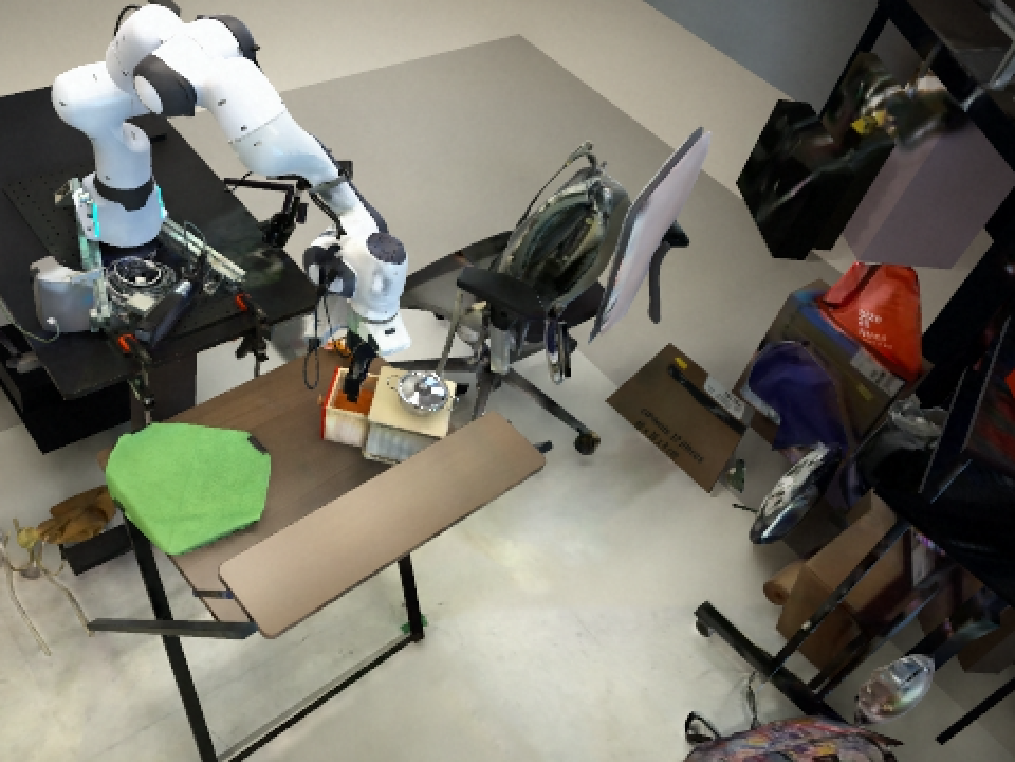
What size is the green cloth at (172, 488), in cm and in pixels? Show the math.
Actual size ~ 28.4 cm
Opposite edges: (108, 488), (265, 488)
Size in pixels = 265 - 108 = 157 px
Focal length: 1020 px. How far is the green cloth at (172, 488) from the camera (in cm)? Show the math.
Depth = focal length * actual size / size in pixels = 1020 * 28.4 / 157 = 184.5 cm
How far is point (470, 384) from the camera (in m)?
3.153
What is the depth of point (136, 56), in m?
1.702
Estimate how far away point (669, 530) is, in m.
2.877
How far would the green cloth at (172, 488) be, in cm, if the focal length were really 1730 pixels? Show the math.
Depth = focal length * actual size / size in pixels = 1730 * 28.4 / 157 = 312.9 cm
